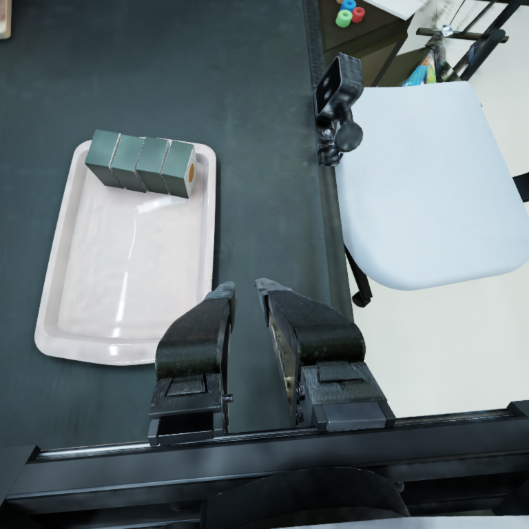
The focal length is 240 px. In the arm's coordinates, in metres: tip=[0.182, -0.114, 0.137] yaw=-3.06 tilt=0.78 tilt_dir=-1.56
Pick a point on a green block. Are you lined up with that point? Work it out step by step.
Green block: pixel (151, 147)
Where the gripper would land, going straight down: (237, 299)
Offset right in the picture ≈ -0.071 m
Offset up in the picture ≈ 0.142 m
Picture right, in the arm's axes = (cos(yaw), sin(yaw)) = (cos(-3.06), sin(-3.06)) = (-0.997, -0.082)
Picture up, in the arm's axes = (-sin(yaw), cos(yaw)) = (0.082, -0.997)
Move = offset right × picture right + offset up × picture up = -0.071 × (-0.997, -0.082) + 0.142 × (0.082, -0.997) = (0.082, -0.136) m
Target = tip + move = (0.182, -0.114) + (0.082, -0.136) = (0.264, -0.250) m
Distance to move = √(0.082² + (-0.136)²) = 0.159 m
Lined up (within 0.02 m)? 0.159 ≥ 0.02, so no
